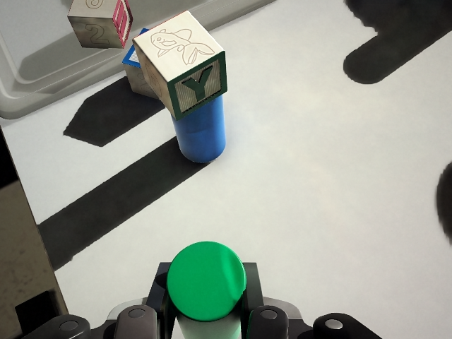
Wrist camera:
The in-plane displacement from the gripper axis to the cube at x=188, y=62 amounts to 0.9 cm left and 8.8 cm up.
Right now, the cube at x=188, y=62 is 9.3 cm from the gripper tips.
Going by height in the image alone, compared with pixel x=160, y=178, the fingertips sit lower.
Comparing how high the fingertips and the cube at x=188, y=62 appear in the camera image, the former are lower.
